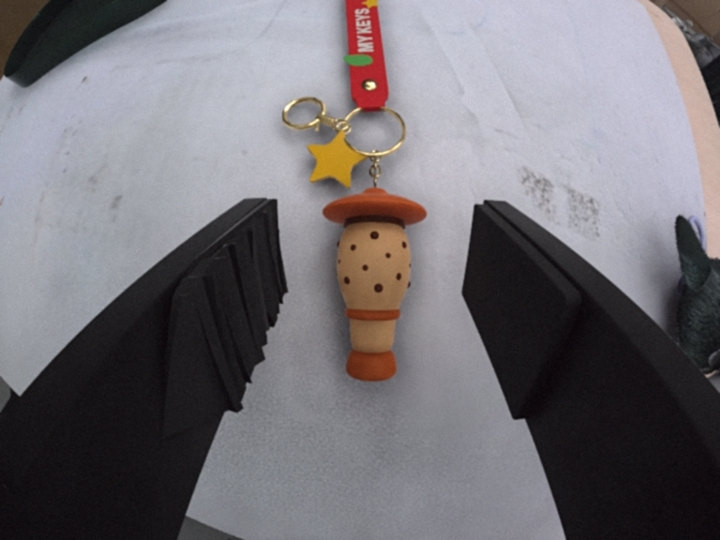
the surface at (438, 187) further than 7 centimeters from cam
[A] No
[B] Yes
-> [B] Yes
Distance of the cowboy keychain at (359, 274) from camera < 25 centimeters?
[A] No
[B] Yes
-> [B] Yes
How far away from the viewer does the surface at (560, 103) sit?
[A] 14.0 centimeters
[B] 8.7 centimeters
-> [A] 14.0 centimeters
